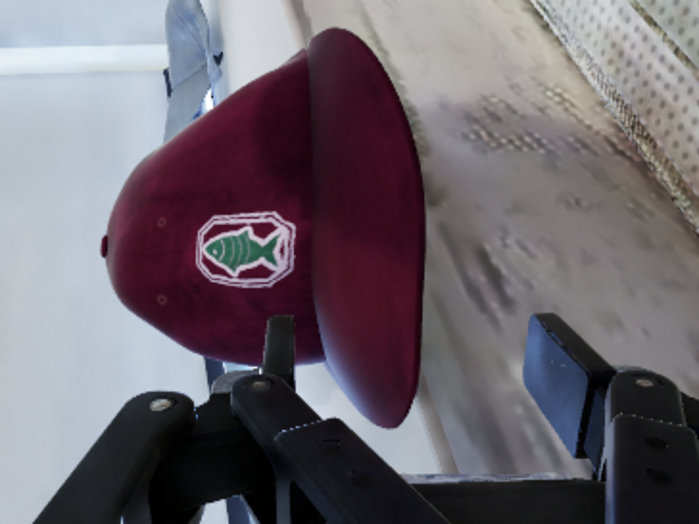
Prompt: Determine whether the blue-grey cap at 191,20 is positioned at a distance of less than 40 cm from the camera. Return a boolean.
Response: false

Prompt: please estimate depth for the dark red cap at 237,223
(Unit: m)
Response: Roughly 0.278 m from the viewpoint.

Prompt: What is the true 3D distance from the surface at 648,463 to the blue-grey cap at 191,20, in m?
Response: My estimate is 0.717 m.

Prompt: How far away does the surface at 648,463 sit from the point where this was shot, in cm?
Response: Roughly 8.8 cm.

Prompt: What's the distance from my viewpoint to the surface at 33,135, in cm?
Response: I'd estimate 86.4 cm.

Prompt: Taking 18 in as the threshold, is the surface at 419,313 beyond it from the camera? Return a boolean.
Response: false

